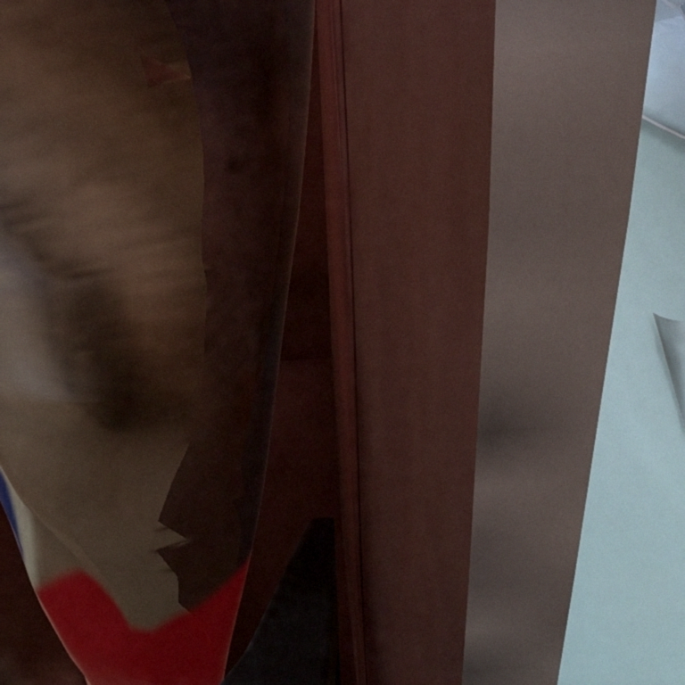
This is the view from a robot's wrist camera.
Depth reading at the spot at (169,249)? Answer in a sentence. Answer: The z-distance from the camera to the spot at (169,249) is 0.090 meters.
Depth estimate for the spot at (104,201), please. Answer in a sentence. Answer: The depth of the spot at (104,201) is 0.084 meters.
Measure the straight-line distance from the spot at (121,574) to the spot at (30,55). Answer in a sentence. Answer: Going straight from the spot at (121,574) to the spot at (30,55) covers 0.055 meters.
